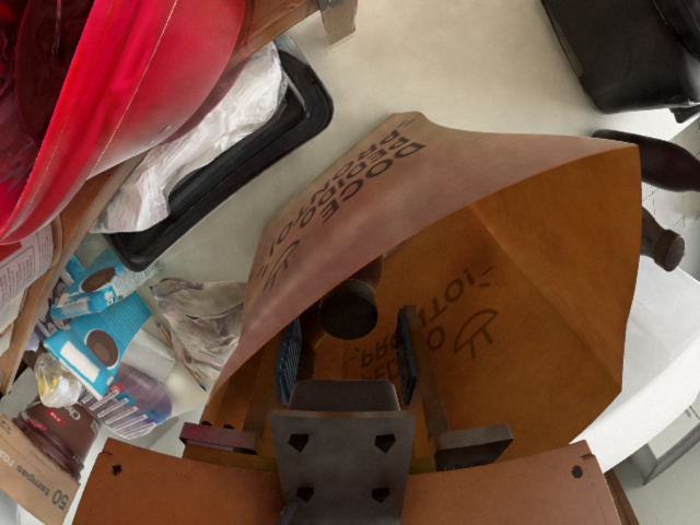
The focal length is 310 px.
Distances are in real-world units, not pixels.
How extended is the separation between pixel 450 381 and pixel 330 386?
16.4 cm

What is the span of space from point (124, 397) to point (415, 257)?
1.699 ft

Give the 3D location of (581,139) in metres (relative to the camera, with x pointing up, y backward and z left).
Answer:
(0.032, -0.062, -0.060)

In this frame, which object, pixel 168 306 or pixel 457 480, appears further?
pixel 168 306

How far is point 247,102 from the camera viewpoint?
0.616ft

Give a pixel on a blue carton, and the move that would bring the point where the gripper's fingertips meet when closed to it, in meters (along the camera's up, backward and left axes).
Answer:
(101,343), offset (-0.070, -0.141, 0.306)

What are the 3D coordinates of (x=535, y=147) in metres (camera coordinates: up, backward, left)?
(0.031, -0.070, -0.049)

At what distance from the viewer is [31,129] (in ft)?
0.381

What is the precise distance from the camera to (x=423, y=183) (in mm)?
94

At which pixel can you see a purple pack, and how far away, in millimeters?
[124,382], 398 millimeters

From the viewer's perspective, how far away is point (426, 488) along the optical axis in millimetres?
66

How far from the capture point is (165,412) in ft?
1.463

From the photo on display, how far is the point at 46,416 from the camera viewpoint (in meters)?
0.362

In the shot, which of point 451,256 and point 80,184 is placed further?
point 451,256

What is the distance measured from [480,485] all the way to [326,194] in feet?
0.536

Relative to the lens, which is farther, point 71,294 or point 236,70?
point 71,294

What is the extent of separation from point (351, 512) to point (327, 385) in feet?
0.105

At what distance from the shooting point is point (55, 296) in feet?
1.060

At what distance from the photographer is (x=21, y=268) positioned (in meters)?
0.147
